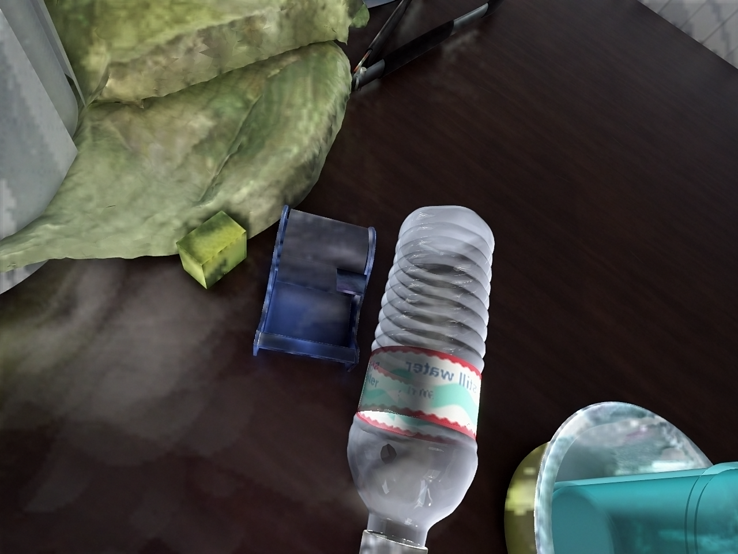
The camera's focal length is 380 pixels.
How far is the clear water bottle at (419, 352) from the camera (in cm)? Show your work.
True size ≈ 17.3 cm
Endpoints: (405, 544), (431, 206)
Size in the image = √((431 − 405)² + (544 − 206)²) = 339 px
Depth = focal length × true size / size in the image = 380 × 17.3 / 339 = 19.4 cm
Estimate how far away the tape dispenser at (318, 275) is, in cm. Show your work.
True size ≈ 8.0 cm
Endpoints: (305, 355), (329, 218)
Size in the image = √((329 − 305)² + (355 − 218)²) = 139 px
Depth = focal length × true size / size in the image = 380 × 8.0 / 139 = 21.9 cm
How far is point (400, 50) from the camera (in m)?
0.355
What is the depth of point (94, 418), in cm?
19.0
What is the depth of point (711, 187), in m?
0.443
